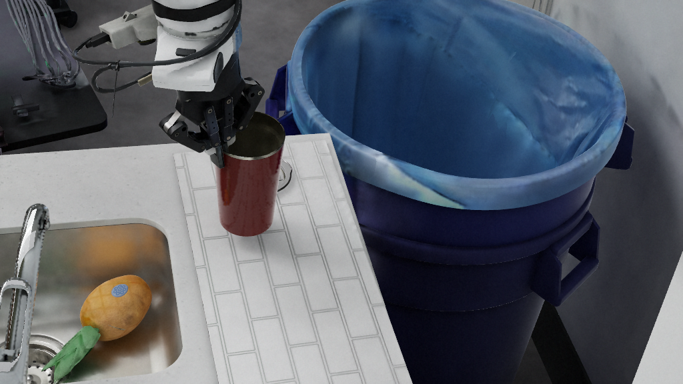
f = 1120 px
Find out if pixel (277, 164) is farther than 0.9 metres from the camera
Yes
What's the camera's distance to the dark red tumbler at (247, 216), in metres? Roughly is fine. Number only.
1.4
is pixel (593, 377) further away than 1 metre from cam
Yes
Which is at a greater distance from the camera, pixel (67, 105) or pixel (369, 367)?
pixel (67, 105)
What distance separates pixel (94, 99) from the camera, in metres? Roughly is fine. Number only.
1.8
